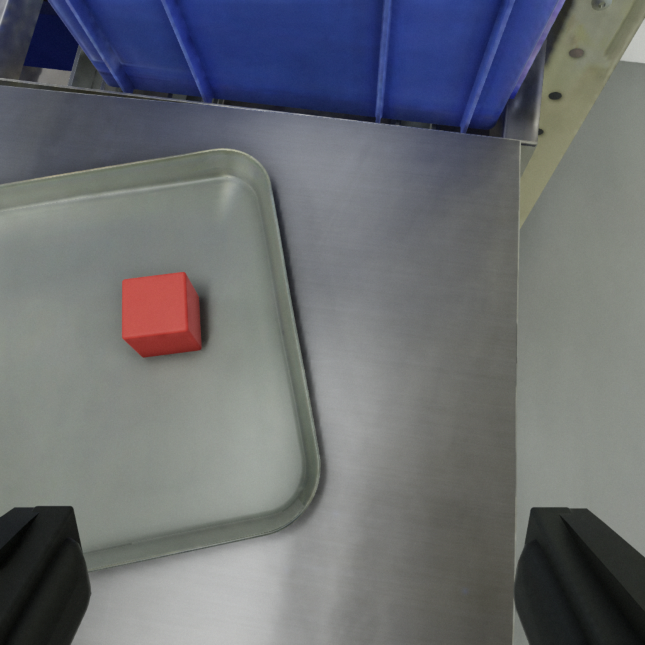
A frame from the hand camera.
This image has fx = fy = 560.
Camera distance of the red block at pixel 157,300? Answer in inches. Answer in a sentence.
That's 12.5 inches.
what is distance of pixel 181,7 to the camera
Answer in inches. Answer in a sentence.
The depth is 14.0 inches.
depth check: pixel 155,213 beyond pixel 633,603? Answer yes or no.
Yes.
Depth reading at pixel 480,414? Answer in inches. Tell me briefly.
Maybe 12.9 inches.
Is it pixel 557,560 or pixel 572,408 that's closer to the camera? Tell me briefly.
Should be pixel 557,560.
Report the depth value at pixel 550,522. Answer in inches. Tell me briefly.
3.7 inches, roughly.
